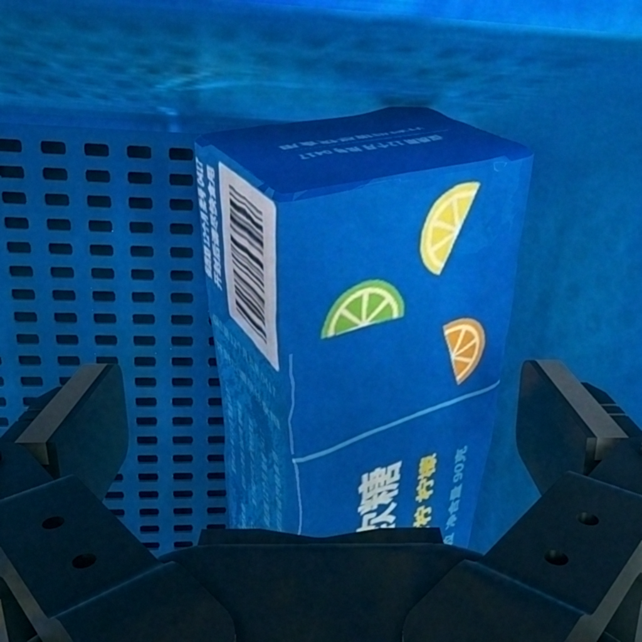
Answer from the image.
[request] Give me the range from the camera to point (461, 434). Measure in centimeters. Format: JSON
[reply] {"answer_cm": 17.6}
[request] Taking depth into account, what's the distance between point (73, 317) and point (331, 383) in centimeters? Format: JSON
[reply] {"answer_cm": 11.4}
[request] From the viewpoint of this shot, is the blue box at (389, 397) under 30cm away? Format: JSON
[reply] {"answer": true}
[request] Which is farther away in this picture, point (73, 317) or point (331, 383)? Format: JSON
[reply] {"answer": "point (73, 317)"}
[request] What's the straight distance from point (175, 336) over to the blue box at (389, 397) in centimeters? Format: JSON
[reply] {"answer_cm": 9.8}
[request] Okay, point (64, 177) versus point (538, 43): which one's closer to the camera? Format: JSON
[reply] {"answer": "point (538, 43)"}
